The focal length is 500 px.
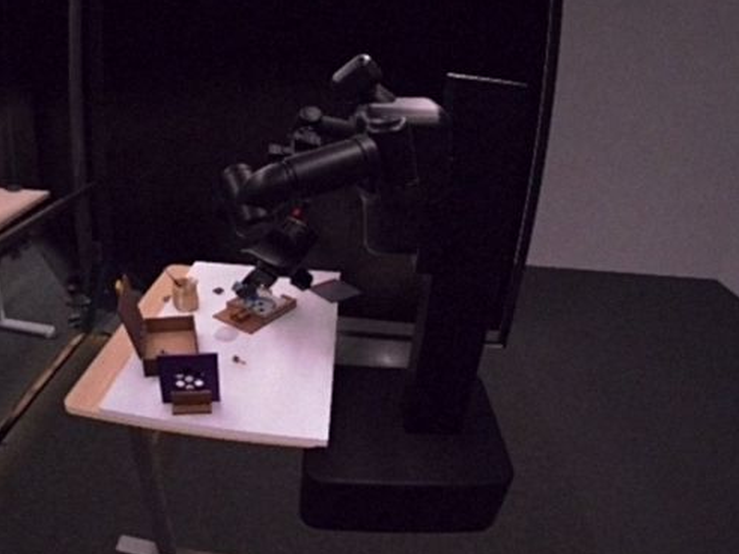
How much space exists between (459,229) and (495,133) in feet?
0.815

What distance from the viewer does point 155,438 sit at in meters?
1.200

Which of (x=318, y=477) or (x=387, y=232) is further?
(x=318, y=477)

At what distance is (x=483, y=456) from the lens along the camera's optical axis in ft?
4.626

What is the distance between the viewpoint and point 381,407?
5.209 ft

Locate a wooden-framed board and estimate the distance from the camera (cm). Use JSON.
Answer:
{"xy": [249, 321], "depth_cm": 134.2}

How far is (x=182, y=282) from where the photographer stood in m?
1.391

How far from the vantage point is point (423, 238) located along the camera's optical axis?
119.9cm

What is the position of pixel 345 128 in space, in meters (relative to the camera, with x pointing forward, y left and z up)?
(1.630, 0.075, 0.494)

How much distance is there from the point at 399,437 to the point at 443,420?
0.139 m

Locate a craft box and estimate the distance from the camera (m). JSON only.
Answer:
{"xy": [155, 336], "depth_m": 1.213}

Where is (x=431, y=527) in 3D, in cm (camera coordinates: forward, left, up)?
(137.6, -19.9, -74.5)

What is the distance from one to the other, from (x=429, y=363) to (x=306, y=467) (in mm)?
443

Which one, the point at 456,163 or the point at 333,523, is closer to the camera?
the point at 456,163

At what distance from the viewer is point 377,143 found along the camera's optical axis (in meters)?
0.929

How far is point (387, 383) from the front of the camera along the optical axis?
5.609 feet

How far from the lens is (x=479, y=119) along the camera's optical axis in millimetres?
1103

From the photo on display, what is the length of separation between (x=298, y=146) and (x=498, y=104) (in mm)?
699

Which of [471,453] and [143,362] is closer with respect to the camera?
[143,362]
